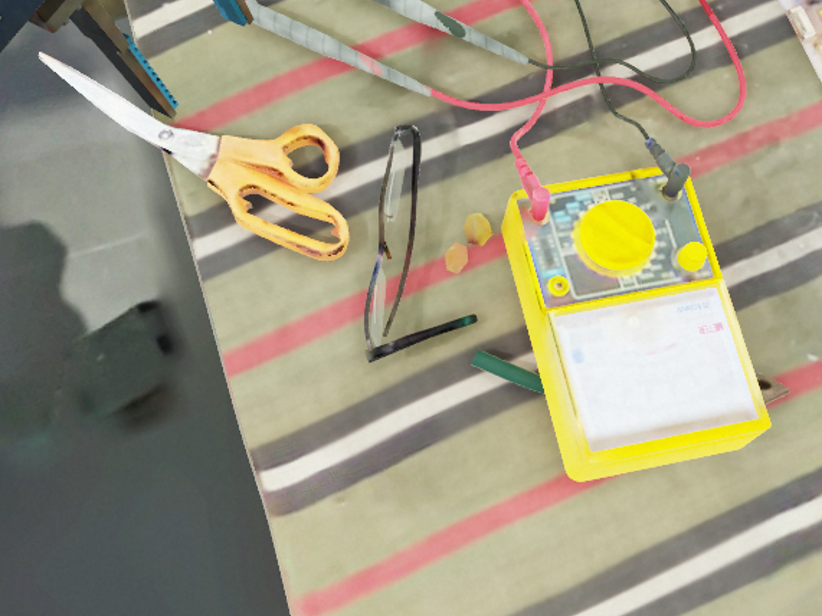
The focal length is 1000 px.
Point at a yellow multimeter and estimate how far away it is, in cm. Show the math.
Position in the image: (648, 363)
Opposite edges: (596, 177), (672, 463)
Apparent span = sqrt((672 - 596)^2 + (463 - 177)^2) = 296 px
Real span ≈ 16.0 cm
Distance from the camera = focal length * real span / apparent span = 1000 * 16.0 / 296 = 54.1 cm
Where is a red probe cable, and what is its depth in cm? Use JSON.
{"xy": [717, 25], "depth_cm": 59.2}
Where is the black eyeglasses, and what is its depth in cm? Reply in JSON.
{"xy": [395, 187], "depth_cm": 56.0}
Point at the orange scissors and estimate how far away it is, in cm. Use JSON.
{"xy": [216, 157], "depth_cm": 56.8}
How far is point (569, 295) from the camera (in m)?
0.518
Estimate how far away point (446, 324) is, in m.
0.546
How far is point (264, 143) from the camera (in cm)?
56.7
